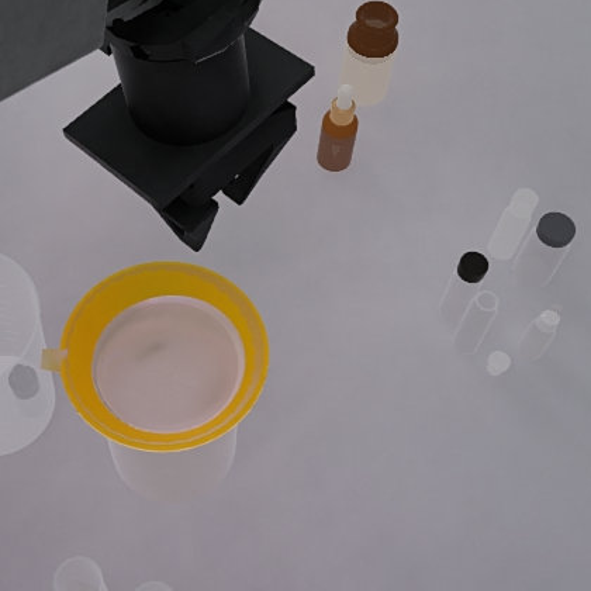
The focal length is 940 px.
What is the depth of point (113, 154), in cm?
42.2
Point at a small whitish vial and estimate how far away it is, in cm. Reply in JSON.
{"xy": [522, 210], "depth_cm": 65.4}
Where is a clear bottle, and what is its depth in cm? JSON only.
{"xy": [543, 256], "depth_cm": 66.1}
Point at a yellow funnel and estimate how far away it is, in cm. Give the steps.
Position in the image: (169, 363)
Edge pixels: (95, 430), (257, 310)
Apparent size = sqrt((257 - 95)^2 + (430 - 310)^2) = 202 px
Real size: about 11.0 cm
Depth = focal length * real size / apparent size = 940 * 11.0 / 202 = 51.2 cm
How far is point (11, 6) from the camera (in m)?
0.27
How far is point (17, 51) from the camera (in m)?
0.28
